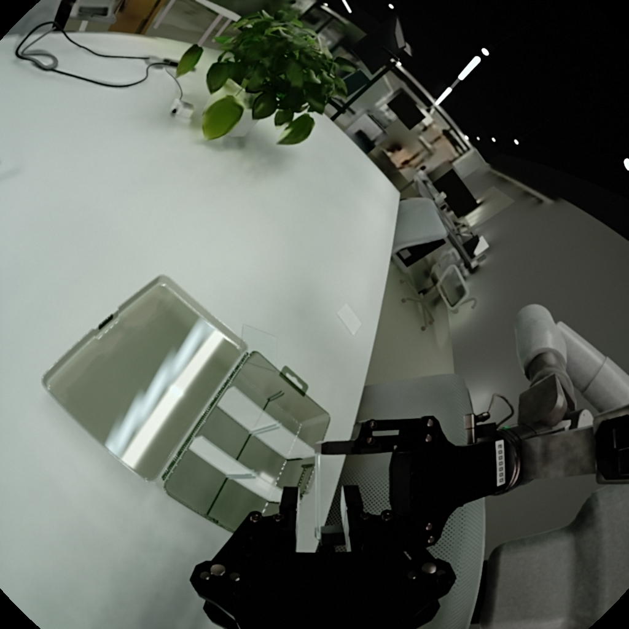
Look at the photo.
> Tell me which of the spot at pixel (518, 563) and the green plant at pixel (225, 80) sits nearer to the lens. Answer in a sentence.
When the spot at pixel (518, 563) and the green plant at pixel (225, 80) are compared by distance to the camera, the closer is the spot at pixel (518, 563).
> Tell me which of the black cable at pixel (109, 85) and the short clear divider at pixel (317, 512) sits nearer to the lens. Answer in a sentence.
When the black cable at pixel (109, 85) and the short clear divider at pixel (317, 512) are compared by distance to the camera, the closer is the short clear divider.
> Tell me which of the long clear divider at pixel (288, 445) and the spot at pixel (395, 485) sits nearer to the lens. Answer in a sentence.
When the long clear divider at pixel (288, 445) and the spot at pixel (395, 485) are compared by distance to the camera, the closer is the spot at pixel (395, 485).
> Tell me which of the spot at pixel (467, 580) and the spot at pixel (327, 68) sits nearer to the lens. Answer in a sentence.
When the spot at pixel (467, 580) and the spot at pixel (327, 68) are compared by distance to the camera, the closer is the spot at pixel (467, 580).
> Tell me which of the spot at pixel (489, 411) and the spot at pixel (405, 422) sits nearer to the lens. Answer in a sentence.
When the spot at pixel (489, 411) and the spot at pixel (405, 422) are compared by distance to the camera, the closer is the spot at pixel (405, 422).
